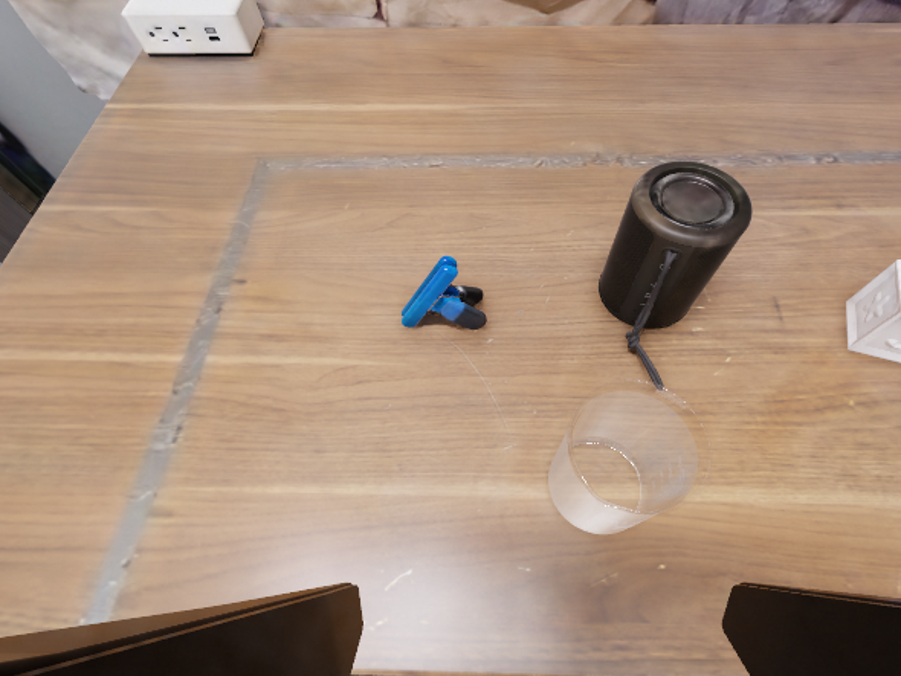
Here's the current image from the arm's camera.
The clear beaker measures 0.101 metres across.
In the comparison between the white power adapter box located at (167,25) and the clear beaker, the closer to the camera is the clear beaker.
Of the blue bag clip and the black speaker, the one farther from the camera is the blue bag clip.
Measured point to point, the clear beaker located at (629,426) and the black speaker located at (681,234) are 0.128 metres apart.
